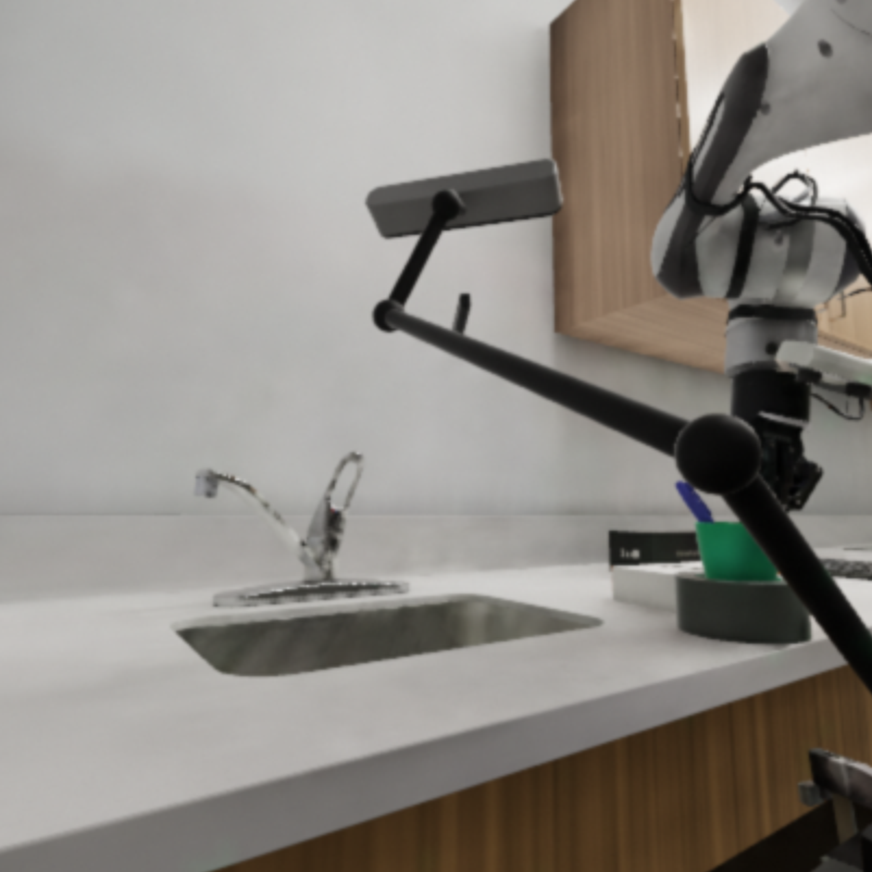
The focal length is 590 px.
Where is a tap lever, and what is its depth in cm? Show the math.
Position in the image: (320, 529)
Opposite edges: (319, 554), (348, 452)
Apparent size = √((348 − 319)² + (554 − 452)²) = 106 px
Actual size ≈ 13.3 cm
Distance from the camera = focal length × actual size / apparent size = 590 × 13.3 / 106 = 74.0 cm
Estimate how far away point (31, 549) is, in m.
0.699
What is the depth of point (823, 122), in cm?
37.7
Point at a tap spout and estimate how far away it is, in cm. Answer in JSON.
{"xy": [281, 531], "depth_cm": 69.3}
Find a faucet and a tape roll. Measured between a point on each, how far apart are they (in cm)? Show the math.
Faucet: at (257, 599), depth ≈ 68.3 cm
Tape roll: at (701, 601), depth ≈ 53.6 cm
Difference across the image ≈ 45.7 cm
Depth difference = 68.3 − 53.6 = 14.7 cm
Total distance = √(difference across the image² + depth difference²) = √(45.7² + 14.7²) = 48.0 cm
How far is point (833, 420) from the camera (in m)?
2.049
